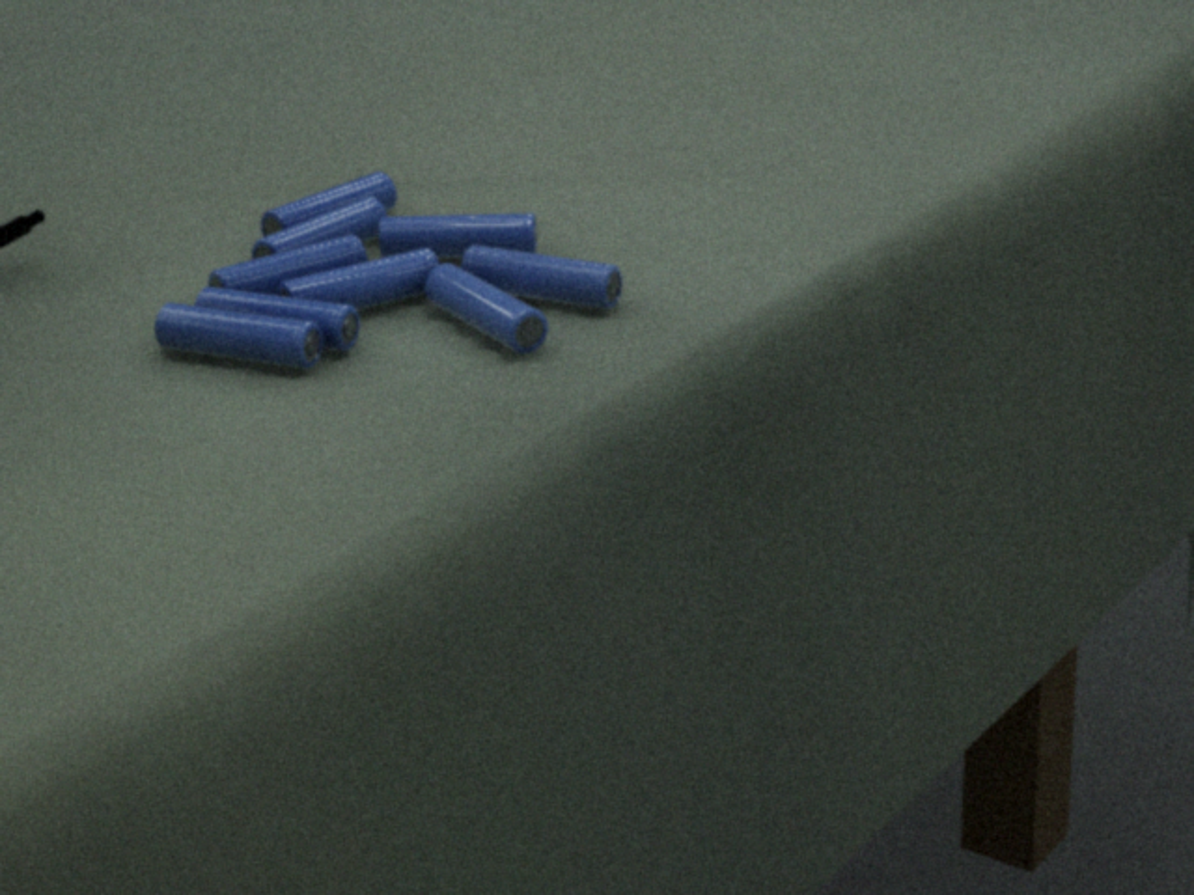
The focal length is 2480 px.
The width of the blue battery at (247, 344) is 1.8 centimeters.
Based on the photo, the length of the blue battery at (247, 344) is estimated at 6.7 centimeters.
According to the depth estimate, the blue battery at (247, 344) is 93.8 centimeters from the camera.
